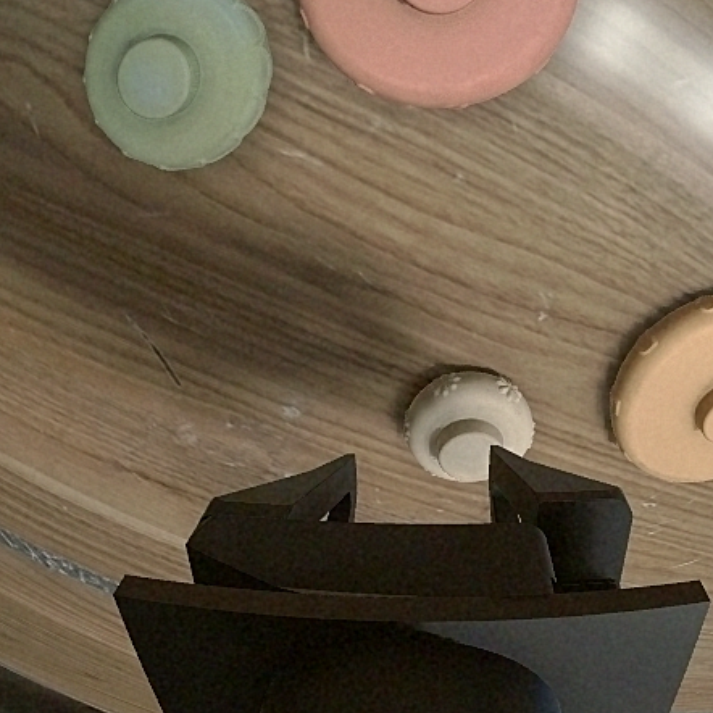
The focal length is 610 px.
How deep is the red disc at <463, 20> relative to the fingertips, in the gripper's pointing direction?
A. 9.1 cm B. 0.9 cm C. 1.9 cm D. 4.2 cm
B
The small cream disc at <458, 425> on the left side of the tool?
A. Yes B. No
B
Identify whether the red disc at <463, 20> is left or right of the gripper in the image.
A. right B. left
A
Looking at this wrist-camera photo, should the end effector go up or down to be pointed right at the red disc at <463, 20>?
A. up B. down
A
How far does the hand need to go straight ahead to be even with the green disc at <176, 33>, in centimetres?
0.8 cm
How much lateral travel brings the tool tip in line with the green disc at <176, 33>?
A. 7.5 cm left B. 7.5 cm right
A
